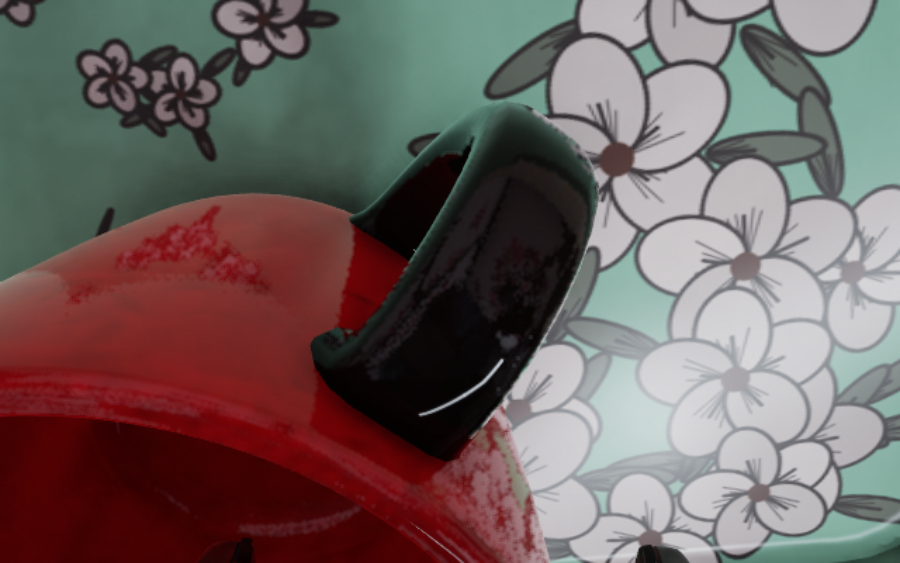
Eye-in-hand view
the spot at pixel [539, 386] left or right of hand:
Right
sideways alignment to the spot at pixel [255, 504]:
3.9cm to the left
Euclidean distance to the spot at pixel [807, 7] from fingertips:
10.9cm
